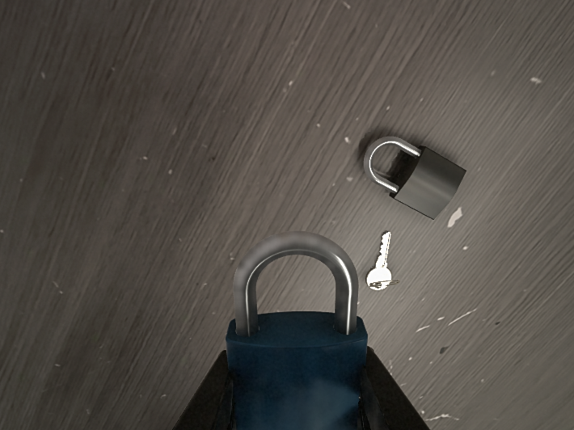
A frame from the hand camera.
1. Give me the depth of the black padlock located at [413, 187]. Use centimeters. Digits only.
16.7
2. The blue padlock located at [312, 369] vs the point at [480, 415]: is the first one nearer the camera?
Yes.
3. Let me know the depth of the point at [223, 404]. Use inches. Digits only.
2.9
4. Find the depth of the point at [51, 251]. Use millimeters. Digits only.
183
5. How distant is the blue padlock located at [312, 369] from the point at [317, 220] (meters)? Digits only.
0.111
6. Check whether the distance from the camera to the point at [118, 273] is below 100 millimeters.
No.
